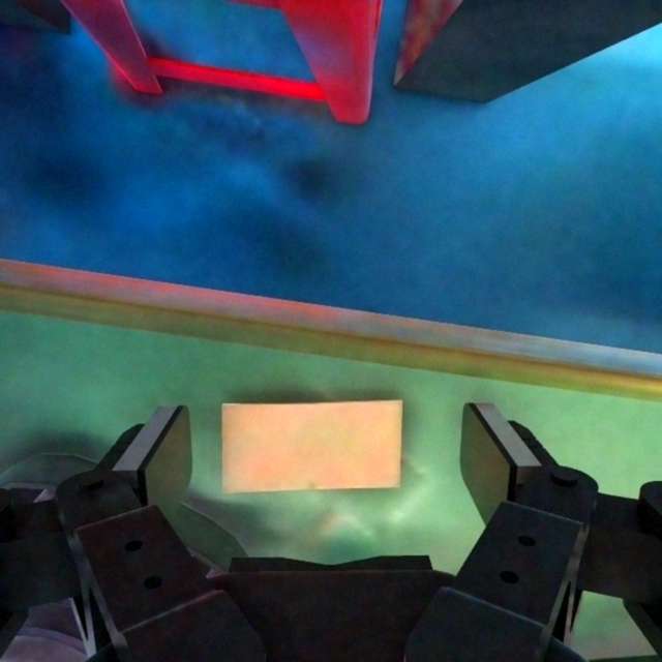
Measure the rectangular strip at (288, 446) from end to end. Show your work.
True size: about 5.1 cm
Endpoints: (222, 448), (401, 444)
Size in the image = sqrt((401 - 222)^2 + (448 - 444)^2) = 179 px
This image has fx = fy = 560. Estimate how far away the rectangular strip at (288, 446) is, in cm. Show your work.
Distance from the camera = focal length * true size / size in the image = 560 * 5.1 / 179 = 16.0 cm
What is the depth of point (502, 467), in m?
0.119
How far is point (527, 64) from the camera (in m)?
0.576
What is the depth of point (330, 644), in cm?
7.0
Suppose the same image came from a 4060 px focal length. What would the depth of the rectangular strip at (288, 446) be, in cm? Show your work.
Distance from the camera = focal length * true size / size in the image = 4060 * 5.1 / 179 = 115.7 cm
